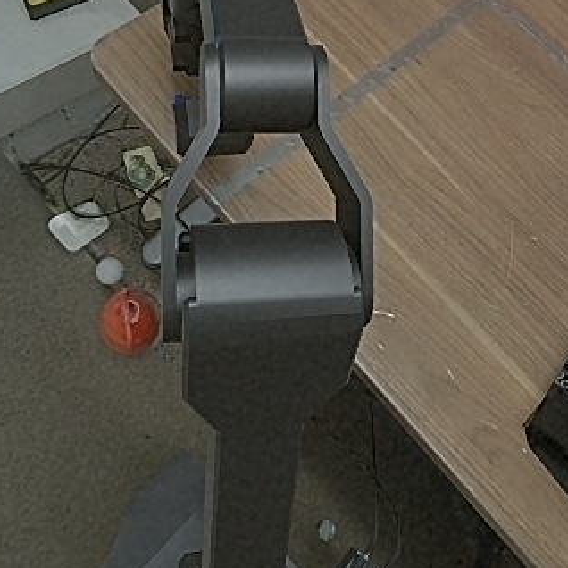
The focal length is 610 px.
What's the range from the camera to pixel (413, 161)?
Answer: 0.65 meters
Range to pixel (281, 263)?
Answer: 0.23 meters
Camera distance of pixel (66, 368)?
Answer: 1.37 meters
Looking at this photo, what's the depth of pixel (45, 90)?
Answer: 1.36 meters
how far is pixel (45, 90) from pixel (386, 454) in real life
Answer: 1.14 meters
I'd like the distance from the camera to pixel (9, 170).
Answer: 1.42 meters
